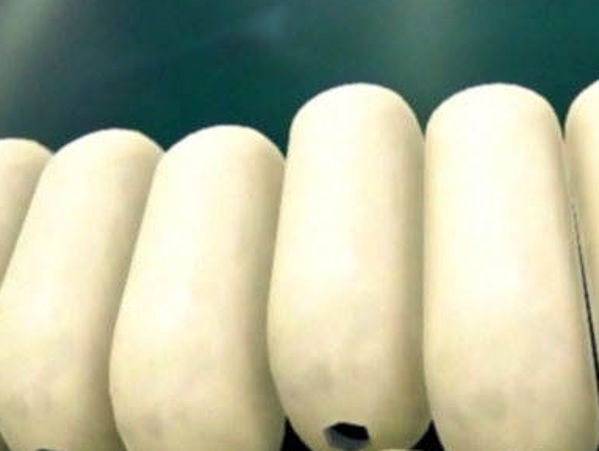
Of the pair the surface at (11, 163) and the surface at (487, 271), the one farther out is the surface at (11, 163).
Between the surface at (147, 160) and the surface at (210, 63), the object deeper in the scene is the surface at (210, 63).
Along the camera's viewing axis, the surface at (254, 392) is 198 millimeters out.
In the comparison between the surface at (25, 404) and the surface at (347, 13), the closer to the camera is the surface at (25, 404).
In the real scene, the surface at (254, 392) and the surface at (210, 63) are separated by 152 millimeters, point to point.
